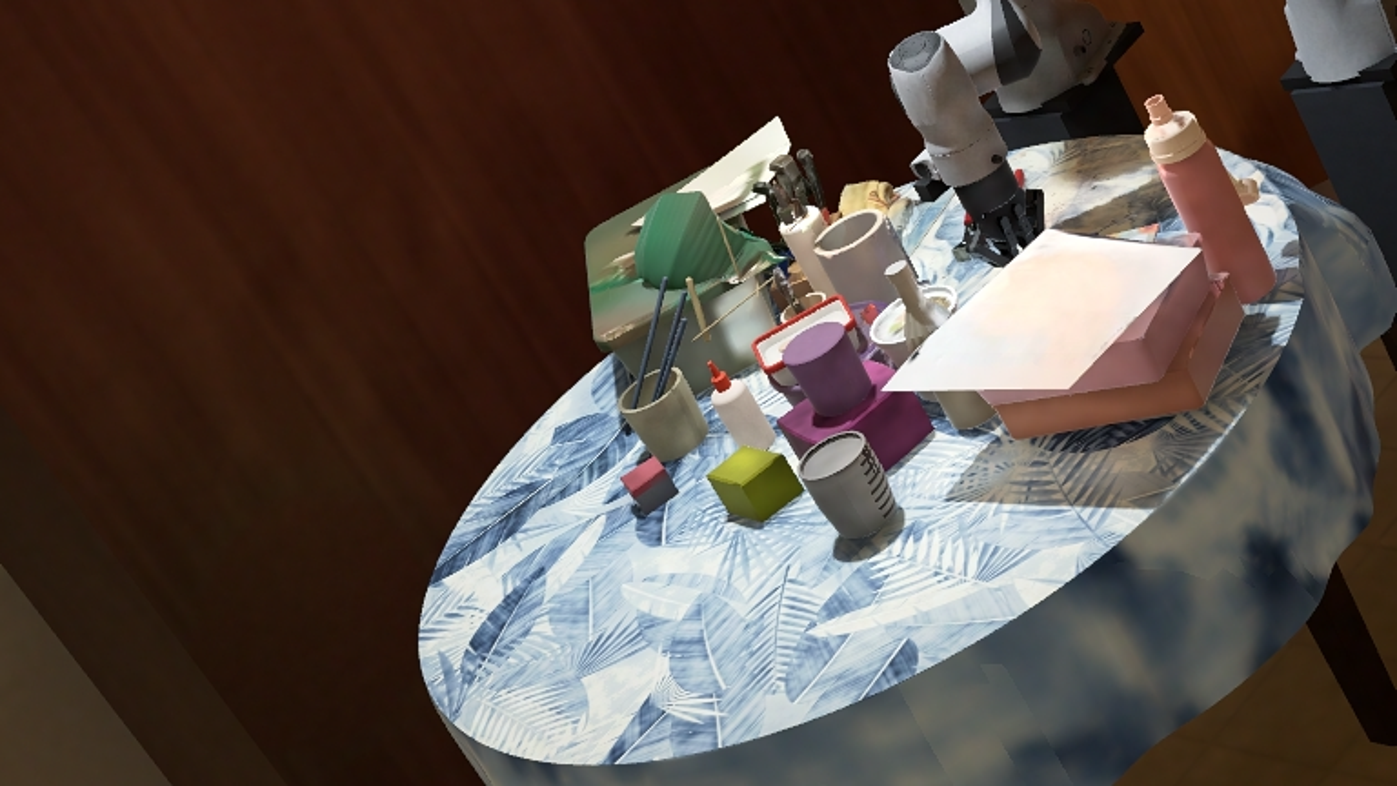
Q: What's the z-distance of the striped grey pot at (x=839, y=472) from the camera?
A: 299 centimeters
Q: Tell me how far into the scene the small red block at (x=641, y=483) sits, measured from the camera.
A: 335 centimeters
Q: The striped grey pot at (x=839, y=472) — how long is it?
A: 12 centimeters
